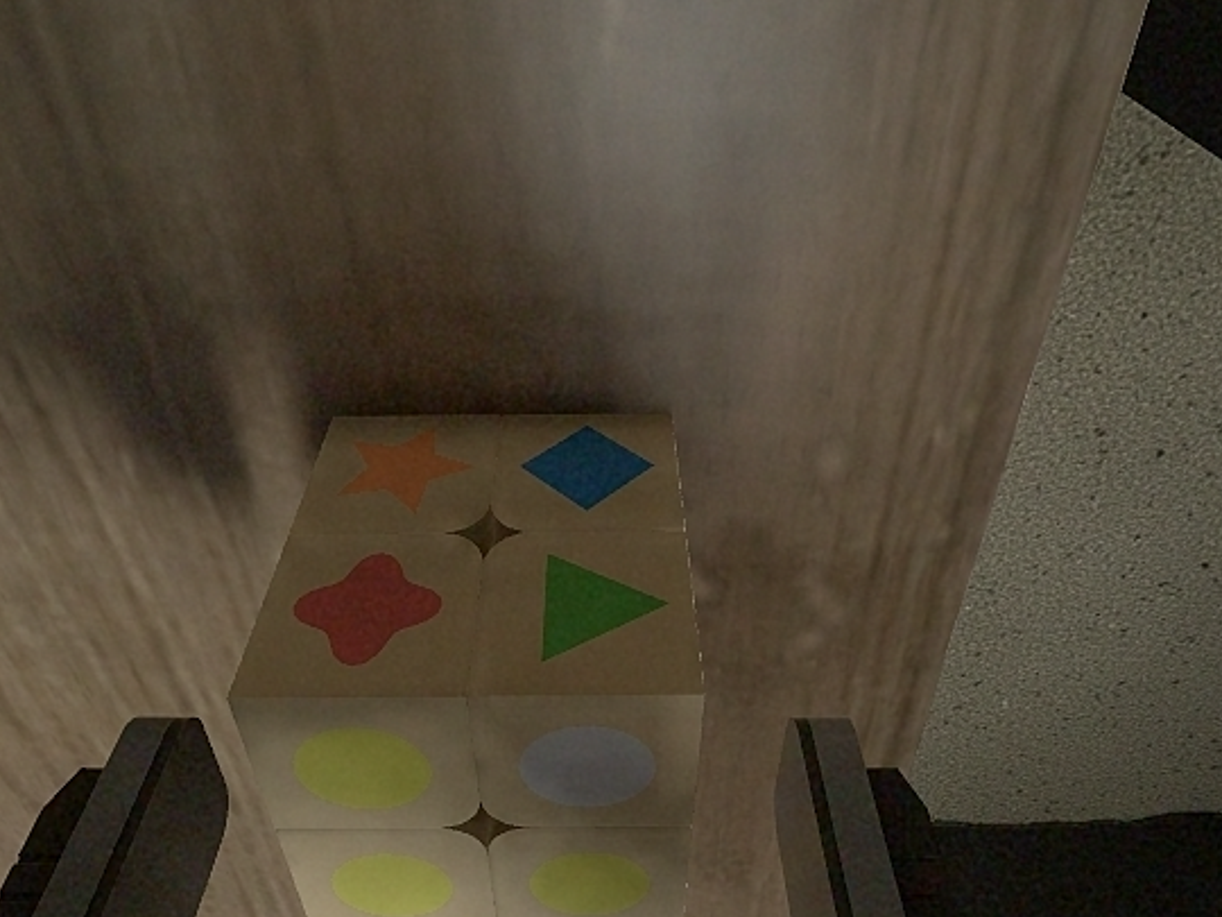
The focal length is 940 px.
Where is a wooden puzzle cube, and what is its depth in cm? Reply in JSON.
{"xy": [440, 580], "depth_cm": 11.0}
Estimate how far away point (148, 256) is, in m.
0.122
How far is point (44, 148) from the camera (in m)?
0.113
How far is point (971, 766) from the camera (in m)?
1.638
